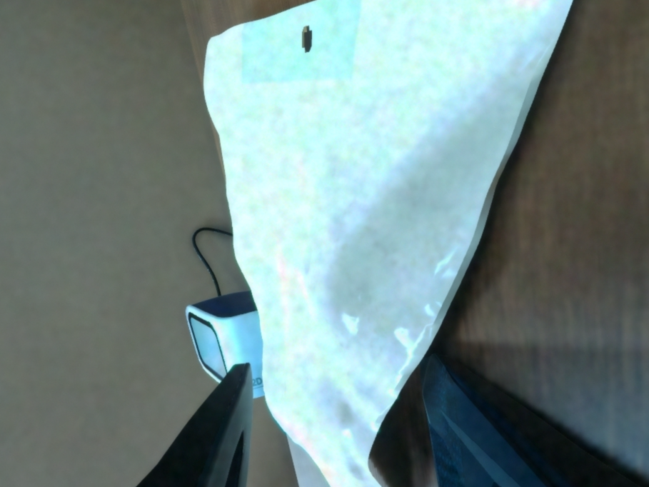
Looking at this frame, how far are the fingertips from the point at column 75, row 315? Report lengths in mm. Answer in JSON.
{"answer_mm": 435}
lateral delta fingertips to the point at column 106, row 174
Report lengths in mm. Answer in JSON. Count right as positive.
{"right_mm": -258}
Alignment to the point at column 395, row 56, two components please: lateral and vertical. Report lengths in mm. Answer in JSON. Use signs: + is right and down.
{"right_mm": 8, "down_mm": -80}
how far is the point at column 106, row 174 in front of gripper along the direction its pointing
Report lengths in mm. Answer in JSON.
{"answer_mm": 331}
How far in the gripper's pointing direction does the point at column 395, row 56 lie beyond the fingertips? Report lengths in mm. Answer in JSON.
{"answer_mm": 9}
